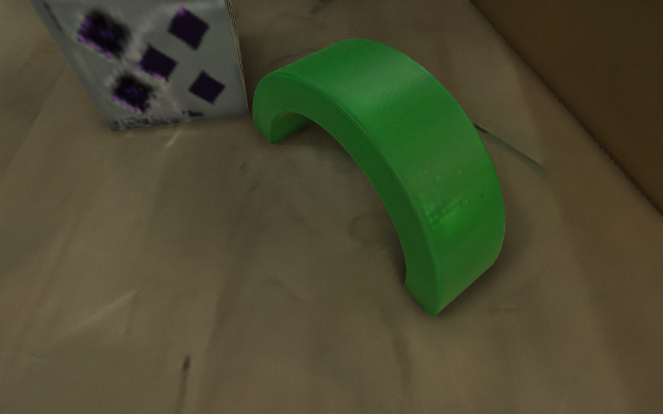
From where the picture was taken, the green arch located at 415,163 is about thirteen centimetres away.
In this image, the depth of the spot at pixel 292,385 is roughly fifteen centimetres.
Between the spot at pixel 577,54 and the spot at pixel 55,391, the object deeper in the scene is the spot at pixel 577,54.
The estimated distance from the spot at pixel 577,54 to the spot at pixel 55,391 is thirty centimetres.
The camera is separated from the spot at pixel 441,398 by fifteen centimetres.
